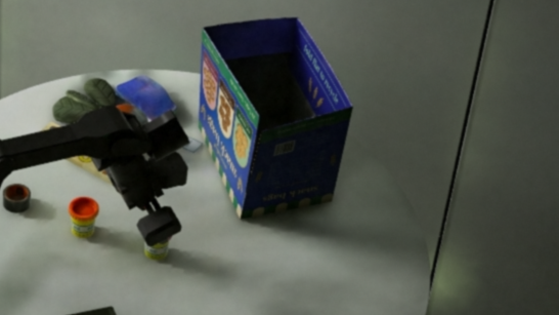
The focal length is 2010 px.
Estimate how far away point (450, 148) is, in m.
3.92
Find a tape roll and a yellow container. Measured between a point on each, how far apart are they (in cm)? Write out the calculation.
Tape roll: at (20, 188), depth ≈ 341.1 cm
Yellow container: at (80, 228), depth ≈ 334.7 cm
Offset across the image ≈ 12.4 cm
Depth offset = 341.1 − 334.7 = 6.4 cm
Distance = √(offset across the image² + depth offset²) = √(12.4² + 6.4²) = 14.0 cm
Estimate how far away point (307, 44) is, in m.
3.46
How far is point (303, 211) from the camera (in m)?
3.45
